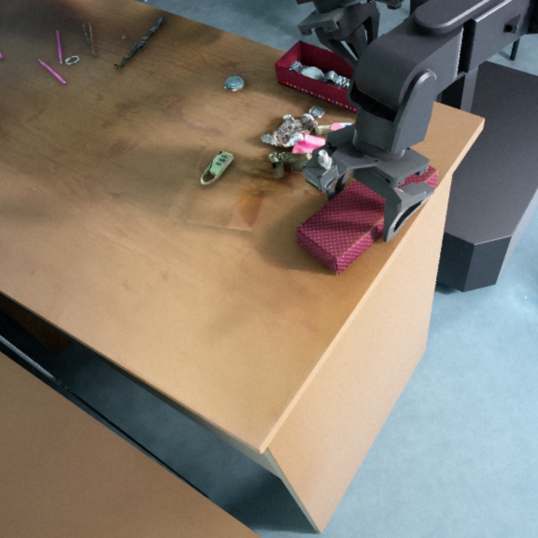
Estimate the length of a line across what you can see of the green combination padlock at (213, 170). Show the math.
Real size ≈ 5.5 cm
Edge pixels: (202, 184), (227, 153)
Size in pixels = √((227 - 202)² + (184 - 153)²) = 40 px
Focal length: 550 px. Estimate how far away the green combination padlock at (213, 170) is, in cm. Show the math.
Distance from the camera = focal length · real size / size in pixels = 550 · 5.5 / 40 = 75.6 cm
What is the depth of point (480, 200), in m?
1.292
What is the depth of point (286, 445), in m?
0.666
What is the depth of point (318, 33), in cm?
70.0
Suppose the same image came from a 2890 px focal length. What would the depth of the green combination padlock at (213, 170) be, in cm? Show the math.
Distance from the camera = focal length · real size / size in pixels = 2890 · 5.5 / 40 = 397.4 cm
